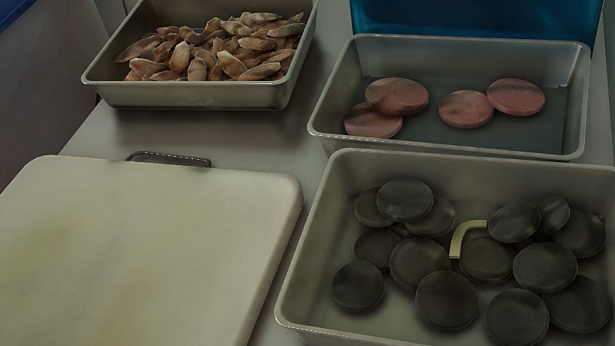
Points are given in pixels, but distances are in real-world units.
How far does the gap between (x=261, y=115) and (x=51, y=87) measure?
0.553 meters

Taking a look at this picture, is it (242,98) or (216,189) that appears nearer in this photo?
(216,189)

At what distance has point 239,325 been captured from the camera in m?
0.503

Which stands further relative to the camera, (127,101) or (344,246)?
(127,101)

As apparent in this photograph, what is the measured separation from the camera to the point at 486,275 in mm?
517

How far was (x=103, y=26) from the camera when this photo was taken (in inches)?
48.26

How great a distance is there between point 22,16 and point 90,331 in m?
0.694

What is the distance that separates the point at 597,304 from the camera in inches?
18.71

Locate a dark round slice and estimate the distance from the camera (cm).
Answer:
(375, 218), 56.1 cm

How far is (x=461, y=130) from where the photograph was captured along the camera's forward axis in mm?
659

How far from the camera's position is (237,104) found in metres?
0.722

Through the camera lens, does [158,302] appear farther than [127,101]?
No

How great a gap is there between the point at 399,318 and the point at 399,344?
76mm

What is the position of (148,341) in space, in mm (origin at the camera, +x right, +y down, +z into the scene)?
(-127, 134, 505)

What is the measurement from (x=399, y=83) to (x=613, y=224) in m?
0.287

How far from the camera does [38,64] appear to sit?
1072mm

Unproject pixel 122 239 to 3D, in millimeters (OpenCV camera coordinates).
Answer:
(-172, 62, 588)

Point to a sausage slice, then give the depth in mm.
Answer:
(414,99), 686 mm

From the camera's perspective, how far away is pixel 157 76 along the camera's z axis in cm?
75.5
